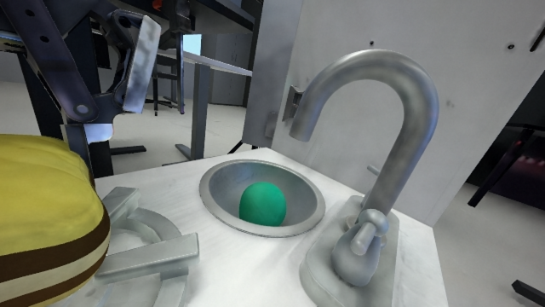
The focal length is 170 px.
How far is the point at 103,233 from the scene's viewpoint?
66 millimetres

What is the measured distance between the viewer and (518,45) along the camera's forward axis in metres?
0.163

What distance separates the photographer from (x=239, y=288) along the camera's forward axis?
0.364ft

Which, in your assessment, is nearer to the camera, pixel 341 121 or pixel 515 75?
pixel 515 75

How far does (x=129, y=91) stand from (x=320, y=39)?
0.285 meters

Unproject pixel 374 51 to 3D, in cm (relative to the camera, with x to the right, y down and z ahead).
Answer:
(6.9, -6.9, 11.4)

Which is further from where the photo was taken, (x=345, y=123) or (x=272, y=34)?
(x=272, y=34)

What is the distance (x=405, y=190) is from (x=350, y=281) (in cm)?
18.8

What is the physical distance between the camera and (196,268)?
117 mm

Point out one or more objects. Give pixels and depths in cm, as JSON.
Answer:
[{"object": "grey tap spout", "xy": [340, 73], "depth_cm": 11.9}, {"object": "tap handle", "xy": [358, 271], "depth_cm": 10.7}]

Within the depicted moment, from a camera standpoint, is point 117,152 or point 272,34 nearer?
point 272,34

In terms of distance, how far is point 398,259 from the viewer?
16.2 cm

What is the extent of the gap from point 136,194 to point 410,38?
340mm

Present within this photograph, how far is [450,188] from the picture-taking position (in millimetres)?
208

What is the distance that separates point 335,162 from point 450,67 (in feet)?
0.587

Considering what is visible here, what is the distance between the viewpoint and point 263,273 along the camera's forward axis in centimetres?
12.3

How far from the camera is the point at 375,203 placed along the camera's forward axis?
0.144m

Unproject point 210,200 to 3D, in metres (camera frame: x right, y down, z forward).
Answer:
(-0.065, 0.050, 0.177)
